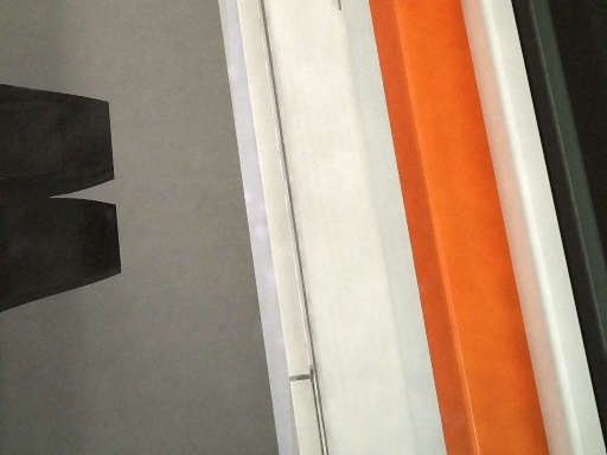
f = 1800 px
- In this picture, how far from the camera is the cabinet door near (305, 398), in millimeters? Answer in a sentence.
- The cabinet door near (305, 398) lies at roughly 873 mm from the camera.
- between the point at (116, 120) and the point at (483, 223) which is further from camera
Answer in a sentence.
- Comparing the point at (483, 223) and the point at (116, 120), the more distant object is the point at (116, 120).
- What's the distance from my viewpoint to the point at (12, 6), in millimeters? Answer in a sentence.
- The point at (12, 6) has a depth from the camera of 1671 mm.
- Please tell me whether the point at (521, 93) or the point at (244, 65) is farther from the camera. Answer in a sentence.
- Out of the point at (521, 93) and the point at (244, 65), the one further from the camera is the point at (244, 65).
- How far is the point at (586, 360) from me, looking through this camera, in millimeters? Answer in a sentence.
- The image puts the point at (586, 360) at a depth of 491 mm.
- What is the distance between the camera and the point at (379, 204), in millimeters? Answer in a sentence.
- From the lens, the point at (379, 204) is about 631 mm away.
